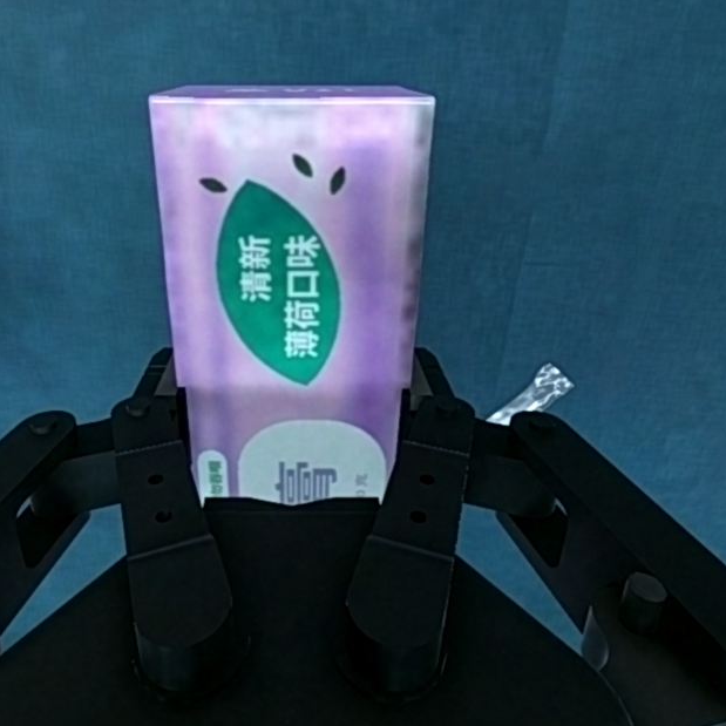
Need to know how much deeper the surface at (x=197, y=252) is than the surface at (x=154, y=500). 24 mm
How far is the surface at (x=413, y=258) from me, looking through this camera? 120 mm
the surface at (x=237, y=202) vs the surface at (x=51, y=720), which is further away the surface at (x=237, y=202)
